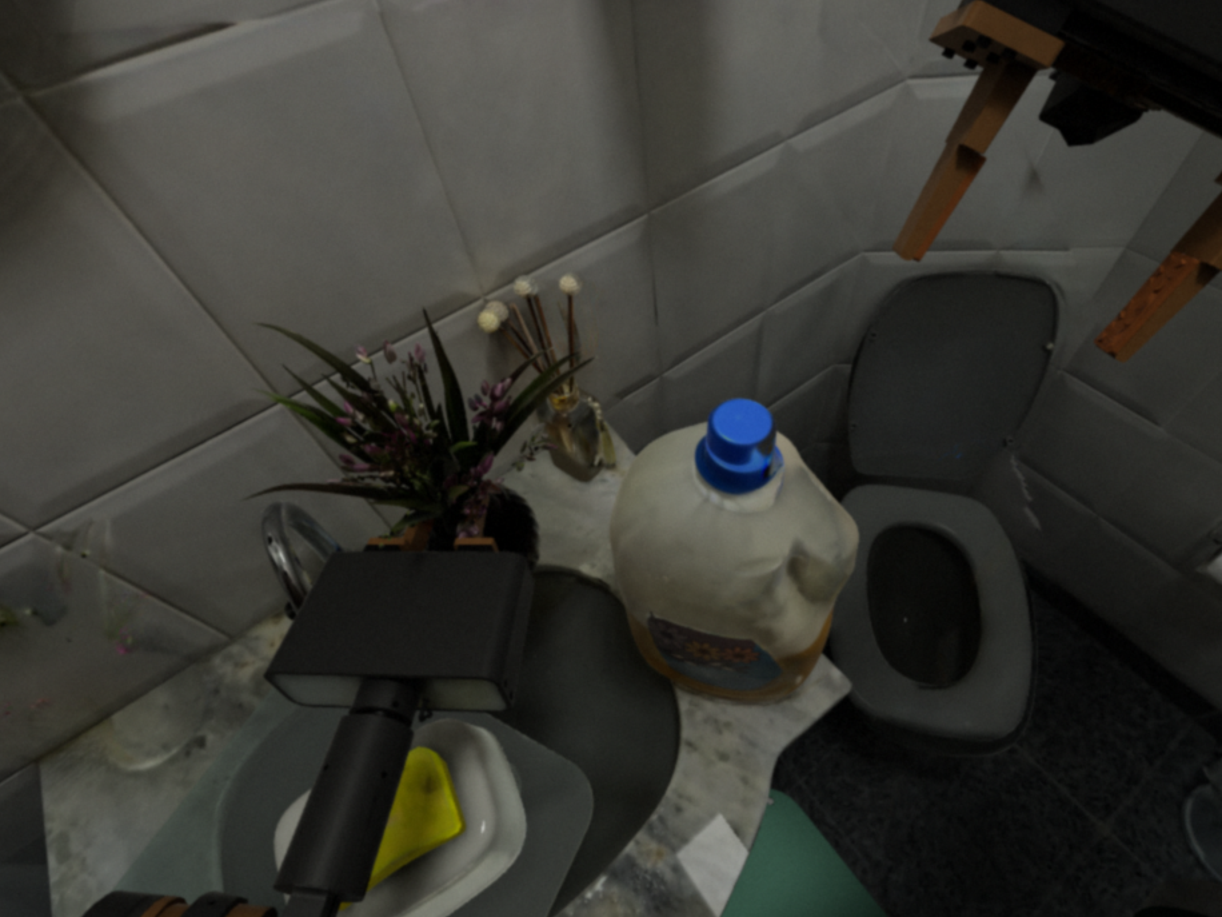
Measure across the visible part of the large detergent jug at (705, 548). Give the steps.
True size ~ 19.1 cm
Edges: (612, 513), (836, 599)
Size in the image = sqrt((836 - 612)**2 + (599 - 513)**2) = 240 px
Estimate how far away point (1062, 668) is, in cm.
135.2
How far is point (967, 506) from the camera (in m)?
1.163
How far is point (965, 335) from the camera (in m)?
1.041
